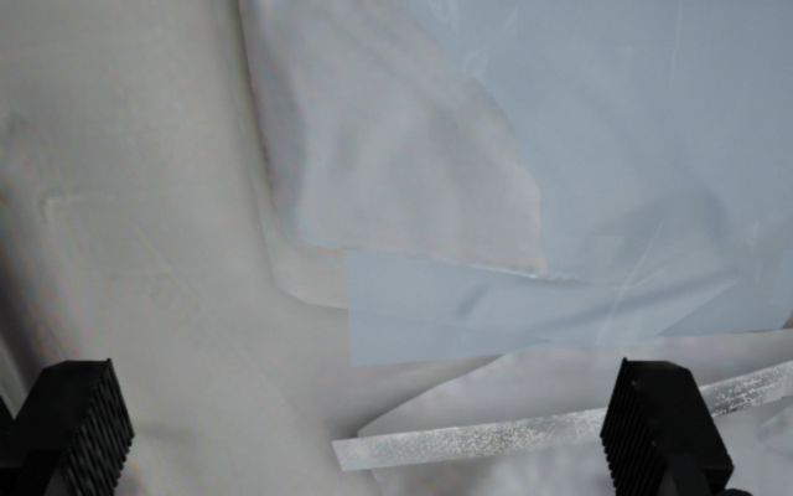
remaining fingertip advance to point (269, 42):
10.9 cm
fingertip approach distance the speckled strip at (521, 432):
8.5 cm
lateral move to align with the speckled strip at (521, 432):
4.7 cm right
